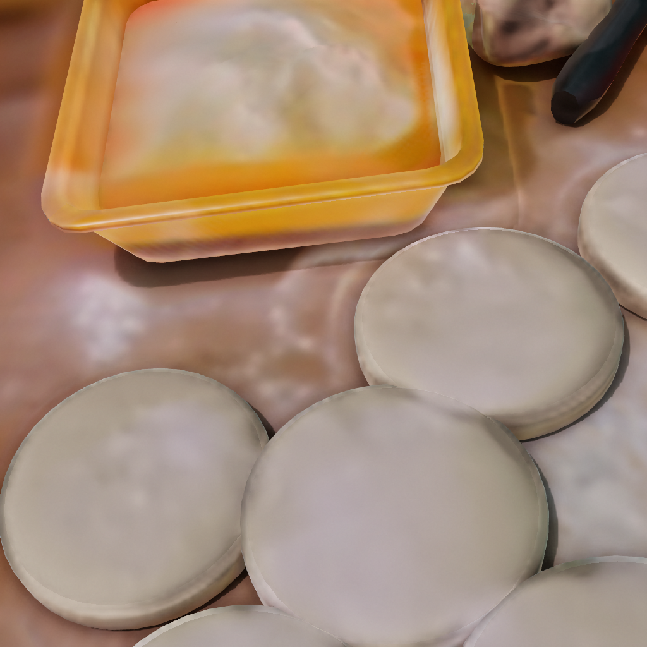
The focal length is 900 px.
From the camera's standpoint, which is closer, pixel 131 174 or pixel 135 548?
pixel 135 548

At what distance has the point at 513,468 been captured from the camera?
21.9cm

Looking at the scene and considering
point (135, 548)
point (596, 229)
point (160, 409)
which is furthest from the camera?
point (596, 229)

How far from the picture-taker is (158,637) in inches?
7.92

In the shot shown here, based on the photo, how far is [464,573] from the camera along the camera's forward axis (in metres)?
0.203

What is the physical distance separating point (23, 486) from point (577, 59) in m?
0.232

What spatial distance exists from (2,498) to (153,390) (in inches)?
1.88

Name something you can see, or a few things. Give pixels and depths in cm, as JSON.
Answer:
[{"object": "black handled knife", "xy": [576, 78], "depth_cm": 30.9}, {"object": "dough round", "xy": [127, 475], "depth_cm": 23.1}]

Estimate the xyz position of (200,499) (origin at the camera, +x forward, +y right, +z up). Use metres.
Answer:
(0.224, -0.031, -0.044)

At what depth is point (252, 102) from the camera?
0.961 feet

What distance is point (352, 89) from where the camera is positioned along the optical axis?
29.9 centimetres

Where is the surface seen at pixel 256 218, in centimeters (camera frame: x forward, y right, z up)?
(26.9, -2.0, 3.1)

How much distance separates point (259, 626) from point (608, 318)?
124 mm

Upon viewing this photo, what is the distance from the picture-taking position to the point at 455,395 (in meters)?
0.235

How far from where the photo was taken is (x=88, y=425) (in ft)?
0.794

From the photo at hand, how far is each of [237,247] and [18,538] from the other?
0.367 ft

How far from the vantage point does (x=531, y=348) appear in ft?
0.794

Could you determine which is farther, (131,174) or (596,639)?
(131,174)
